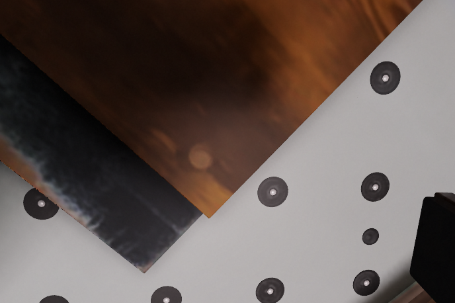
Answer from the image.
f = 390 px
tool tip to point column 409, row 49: 22 cm
